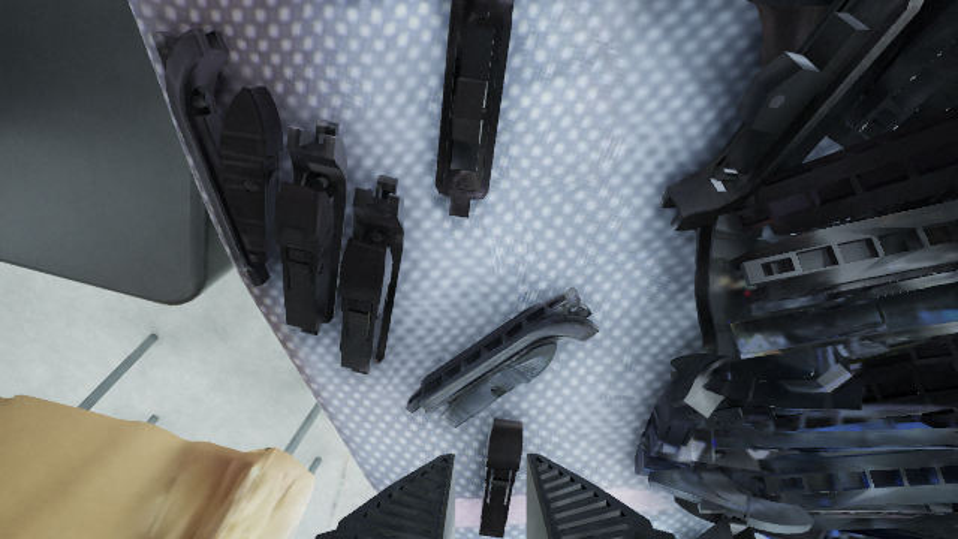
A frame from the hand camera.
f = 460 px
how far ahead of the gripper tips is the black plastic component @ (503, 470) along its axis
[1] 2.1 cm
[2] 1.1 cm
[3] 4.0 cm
[3] 4.0 cm

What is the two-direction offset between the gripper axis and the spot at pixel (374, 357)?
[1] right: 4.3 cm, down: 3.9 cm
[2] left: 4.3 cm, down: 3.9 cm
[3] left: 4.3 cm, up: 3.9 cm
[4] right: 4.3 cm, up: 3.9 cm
[3] left: 4.3 cm, up: 3.9 cm

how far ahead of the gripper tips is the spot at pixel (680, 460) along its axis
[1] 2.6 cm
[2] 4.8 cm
[1] 2.6 cm

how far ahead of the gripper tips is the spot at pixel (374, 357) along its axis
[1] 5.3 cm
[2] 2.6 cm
[2] 2.6 cm

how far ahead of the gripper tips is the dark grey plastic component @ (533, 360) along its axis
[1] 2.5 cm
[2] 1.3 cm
[2] 1.3 cm

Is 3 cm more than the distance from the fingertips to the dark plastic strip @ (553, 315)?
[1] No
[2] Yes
[1] No

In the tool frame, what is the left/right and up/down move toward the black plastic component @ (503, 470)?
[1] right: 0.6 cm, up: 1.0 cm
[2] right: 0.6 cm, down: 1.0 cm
[2] right: 0.6 cm, down: 1.0 cm

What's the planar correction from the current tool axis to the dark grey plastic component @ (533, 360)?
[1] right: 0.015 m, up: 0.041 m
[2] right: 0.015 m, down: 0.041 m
[1] right: 0.015 m, up: 0.041 m

